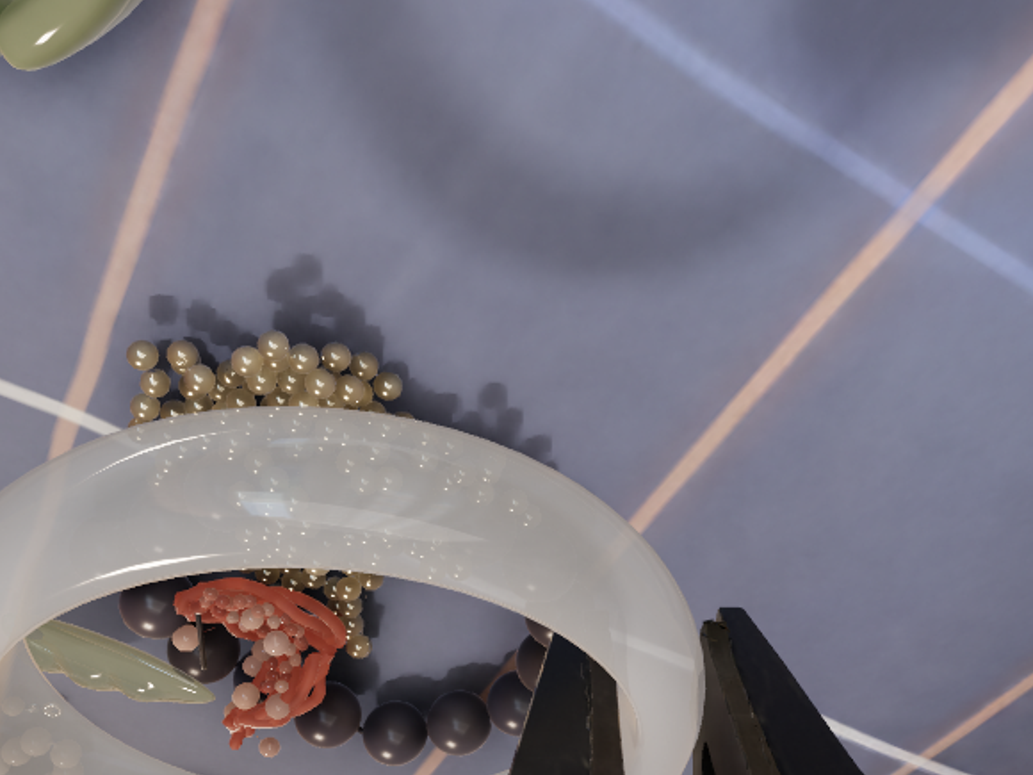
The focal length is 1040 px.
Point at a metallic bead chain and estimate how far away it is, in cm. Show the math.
Location: (328, 380)
Edges: (140, 381), (377, 370)
Apparent span = sqrt((377 - 140)**2 + (381 - 370)**2) = 237 px
Real span ~ 3.6 cm
Depth = focal length * real span / apparent span = 1040 * 3.6 / 237 = 15.8 cm
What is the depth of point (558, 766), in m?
0.084
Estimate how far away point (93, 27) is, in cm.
11.2
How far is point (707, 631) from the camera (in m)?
0.103
